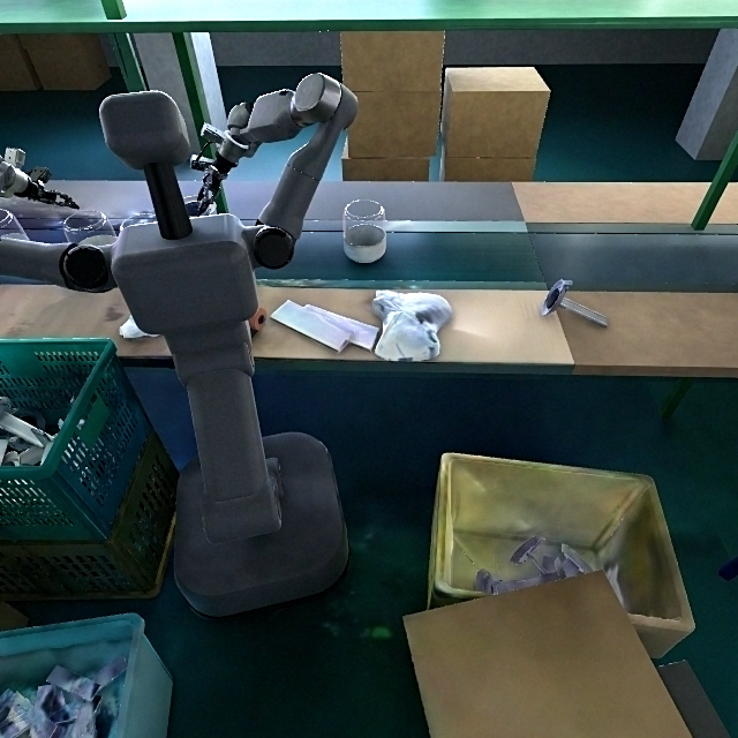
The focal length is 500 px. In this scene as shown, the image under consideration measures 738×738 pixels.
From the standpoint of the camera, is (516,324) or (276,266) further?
(516,324)

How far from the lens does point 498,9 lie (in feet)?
4.243

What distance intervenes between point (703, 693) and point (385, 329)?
123.1cm

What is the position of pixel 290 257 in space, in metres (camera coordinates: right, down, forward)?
(-0.193, -0.271, 1.220)

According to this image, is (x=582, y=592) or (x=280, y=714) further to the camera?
(x=280, y=714)

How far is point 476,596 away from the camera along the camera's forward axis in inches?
53.10

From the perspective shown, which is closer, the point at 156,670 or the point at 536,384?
the point at 156,670

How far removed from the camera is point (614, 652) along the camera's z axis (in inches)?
48.06

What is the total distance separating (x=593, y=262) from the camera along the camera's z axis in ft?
6.383

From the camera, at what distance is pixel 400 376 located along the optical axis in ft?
8.293

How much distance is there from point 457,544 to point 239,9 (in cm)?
184.4

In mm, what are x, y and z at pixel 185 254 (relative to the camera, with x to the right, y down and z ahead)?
(-410, -256, 1117)

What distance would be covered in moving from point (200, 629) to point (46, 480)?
79.1cm

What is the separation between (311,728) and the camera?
1512 millimetres

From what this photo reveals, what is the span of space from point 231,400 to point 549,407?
1599mm

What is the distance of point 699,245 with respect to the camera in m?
2.019

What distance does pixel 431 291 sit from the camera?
181.9 cm

